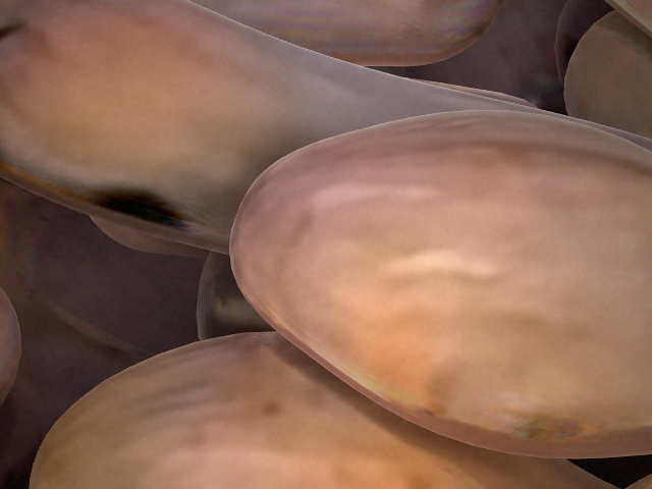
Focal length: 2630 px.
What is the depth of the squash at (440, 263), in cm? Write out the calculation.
Actual size: about 11.2 cm
Edges: (440, 112), (440, 435)
Size in the image = 435 - 112 = 323 px
Distance from the camera = focal length * actual size / size in the image = 2630 * 11.2 / 323 = 91.2 cm
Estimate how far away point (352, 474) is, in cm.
92.4
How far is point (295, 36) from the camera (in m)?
1.113
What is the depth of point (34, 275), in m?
1.105
